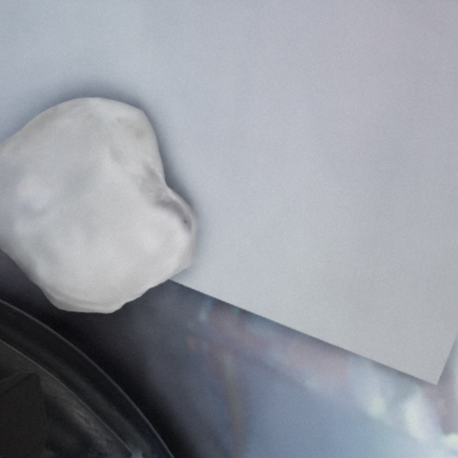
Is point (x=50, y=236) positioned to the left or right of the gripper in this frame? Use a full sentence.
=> From the hand's current position, point (x=50, y=236) is to the left.
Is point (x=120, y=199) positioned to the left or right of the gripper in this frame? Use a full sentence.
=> From the hand's current position, point (x=120, y=199) is to the left.
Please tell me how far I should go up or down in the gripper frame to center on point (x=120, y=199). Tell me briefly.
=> It's 2.1 cm down in the gripper's frame.
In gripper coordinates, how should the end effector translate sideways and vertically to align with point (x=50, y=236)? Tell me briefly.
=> Move the gripper 10.1 cm left and 3.3 cm down.
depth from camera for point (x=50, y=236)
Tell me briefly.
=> Along the camera's viewing axis, point (x=50, y=236) is 25.6 cm out.
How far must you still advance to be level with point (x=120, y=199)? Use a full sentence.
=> Measured along the approach axis, the fingertips are short of point (x=120, y=199) by 14.9 cm.
